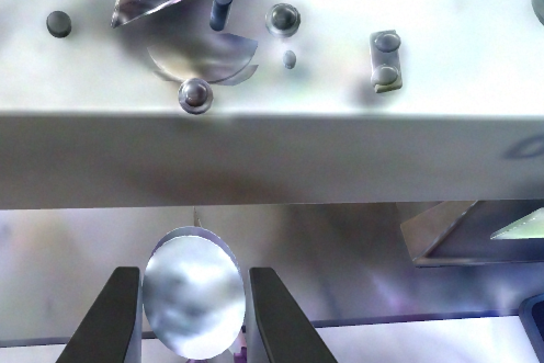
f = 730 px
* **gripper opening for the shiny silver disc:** 17 millimeters
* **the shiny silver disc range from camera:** 123 millimeters
